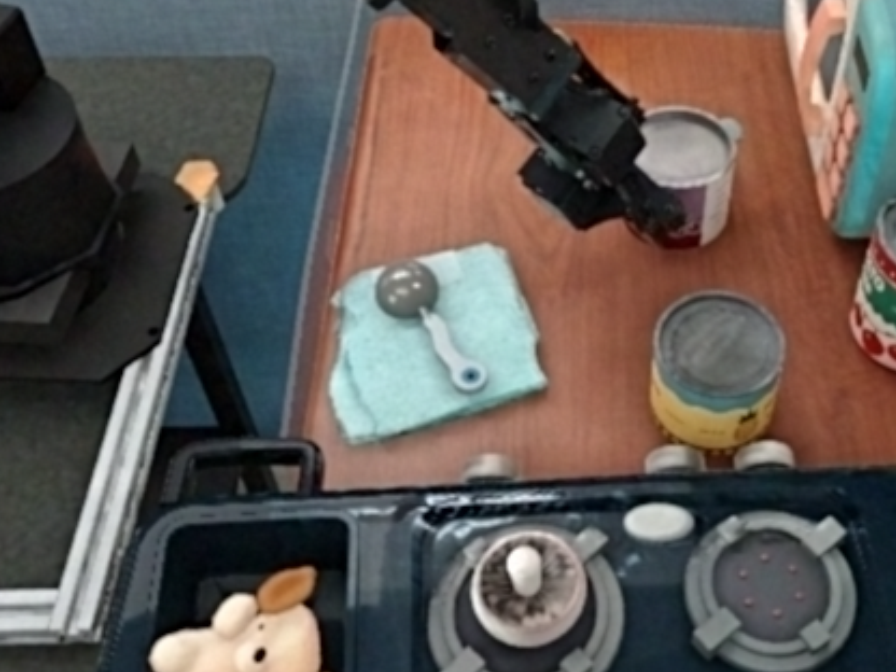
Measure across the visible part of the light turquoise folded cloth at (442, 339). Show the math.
True size ≈ 10.8 cm
Edges: (334, 367), (531, 317)
Size in pixels = √((531 − 334)² + (367 − 317)²) = 203 px
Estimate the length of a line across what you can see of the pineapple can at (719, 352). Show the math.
True size ≈ 8.4 cm
Edges: (711, 456), (724, 290)
Size in pixels = √((724 − 711)² + (456 − 290)²) = 167 px
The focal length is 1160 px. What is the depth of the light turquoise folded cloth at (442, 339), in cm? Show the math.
Depth = focal length × true size / size in pixels = 1160 × 10.8 / 203 = 61.7 cm
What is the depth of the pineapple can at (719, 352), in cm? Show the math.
Depth = focal length × true size / size in pixels = 1160 × 8.4 / 167 = 58.3 cm
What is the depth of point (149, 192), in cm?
72.9
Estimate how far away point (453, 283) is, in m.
0.65
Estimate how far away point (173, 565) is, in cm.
50.6
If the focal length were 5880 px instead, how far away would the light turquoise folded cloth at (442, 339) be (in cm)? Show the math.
Depth = focal length × true size / size in pixels = 5880 × 10.8 / 203 = 312.8 cm
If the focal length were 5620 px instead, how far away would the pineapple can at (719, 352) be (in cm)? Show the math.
Depth = focal length × true size / size in pixels = 5620 × 8.4 / 167 = 282.7 cm
